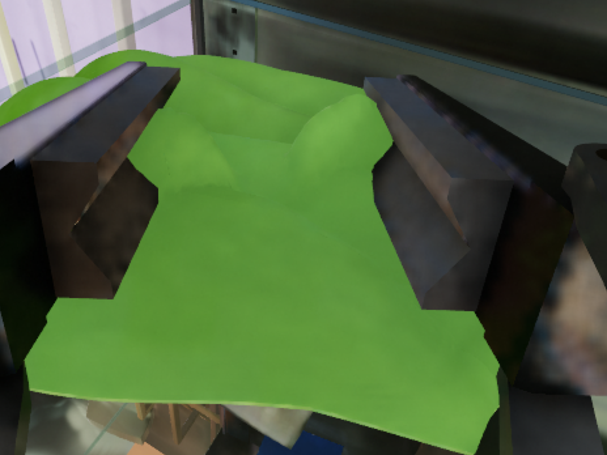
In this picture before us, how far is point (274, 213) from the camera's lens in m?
0.091

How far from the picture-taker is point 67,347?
0.297 feet

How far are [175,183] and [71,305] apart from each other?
0.031 meters

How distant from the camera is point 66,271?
63 millimetres

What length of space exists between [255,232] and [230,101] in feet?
0.170

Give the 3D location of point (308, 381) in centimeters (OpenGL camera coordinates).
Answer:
(0.1, -2.7, -8.8)

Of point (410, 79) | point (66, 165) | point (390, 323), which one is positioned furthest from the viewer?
point (410, 79)

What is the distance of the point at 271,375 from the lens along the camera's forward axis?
0.089m

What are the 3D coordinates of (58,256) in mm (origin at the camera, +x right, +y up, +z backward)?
(-31, -4, -62)

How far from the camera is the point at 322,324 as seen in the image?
0.085 meters

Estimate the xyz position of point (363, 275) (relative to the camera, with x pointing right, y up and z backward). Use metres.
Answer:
(0.010, -0.008, -0.086)

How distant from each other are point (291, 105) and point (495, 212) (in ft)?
0.289

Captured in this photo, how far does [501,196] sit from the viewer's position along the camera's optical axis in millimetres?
62

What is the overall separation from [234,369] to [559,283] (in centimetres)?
5.7

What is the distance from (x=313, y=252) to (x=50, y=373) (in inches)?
2.18

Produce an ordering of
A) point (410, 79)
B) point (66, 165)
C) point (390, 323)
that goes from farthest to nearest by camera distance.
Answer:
point (410, 79)
point (390, 323)
point (66, 165)

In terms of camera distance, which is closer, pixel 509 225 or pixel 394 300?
pixel 509 225

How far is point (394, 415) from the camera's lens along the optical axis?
3.42 inches

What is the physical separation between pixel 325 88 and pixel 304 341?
0.079 meters

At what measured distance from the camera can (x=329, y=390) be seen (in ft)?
0.287

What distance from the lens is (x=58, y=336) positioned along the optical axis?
0.091 metres

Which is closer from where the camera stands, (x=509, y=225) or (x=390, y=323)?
(x=509, y=225)
